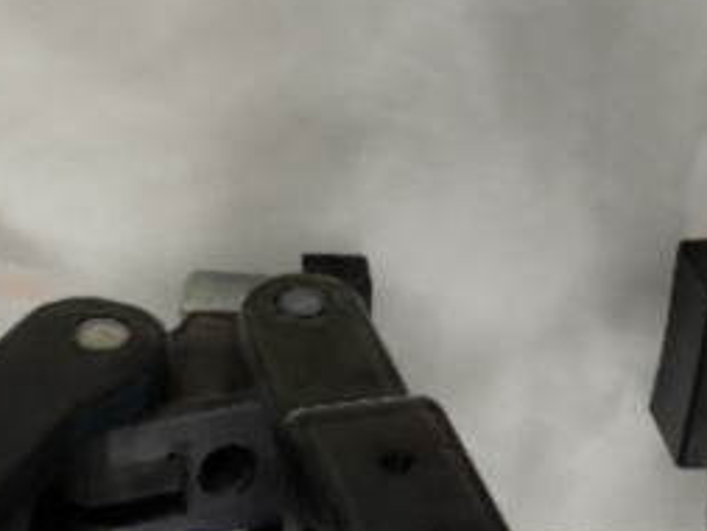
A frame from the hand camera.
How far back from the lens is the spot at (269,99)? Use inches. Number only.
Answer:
5.1
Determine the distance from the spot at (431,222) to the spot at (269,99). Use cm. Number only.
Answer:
2.1
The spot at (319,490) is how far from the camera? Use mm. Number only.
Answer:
98
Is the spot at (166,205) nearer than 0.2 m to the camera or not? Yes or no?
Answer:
yes
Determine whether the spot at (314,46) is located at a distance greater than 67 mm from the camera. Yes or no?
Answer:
yes
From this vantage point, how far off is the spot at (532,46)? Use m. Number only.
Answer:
0.130
